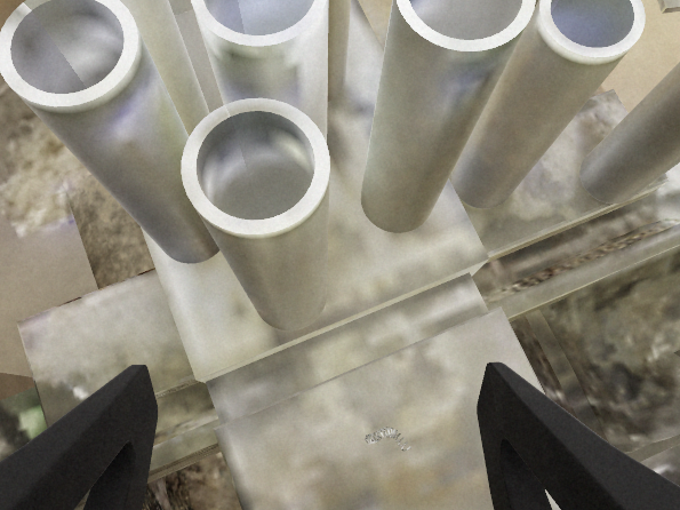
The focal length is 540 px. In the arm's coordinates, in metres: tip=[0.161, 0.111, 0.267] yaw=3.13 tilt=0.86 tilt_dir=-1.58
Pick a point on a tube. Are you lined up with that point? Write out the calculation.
Tube: pixel (263, 190)
Going straight down, the gripper lands at: (321, 410)
Error right in the picture ≈ -0.023 m
Error up in the picture ≈ 0.084 m
Picture right, in the arm's axes = (cos(yaw), sin(yaw)) = (cos(3.13), sin(3.13)) = (-1.000, 0.012)
Picture up, in the arm's axes = (-sin(yaw), cos(yaw)) = (-0.012, -1.000)
Move = error right × picture right + error up × picture up = -0.023 × (-1.000, 0.012) + 0.084 × (-0.012, -1.000) = (0.022, -0.084) m
Target = tip + move = (0.161, 0.111) + (0.022, -0.084) = (0.183, 0.027) m
Length of the move = √(0.022² + (-0.084)²) = 0.087 m
Lined up (within 0.02 m)? 0.087 ≥ 0.02, so no
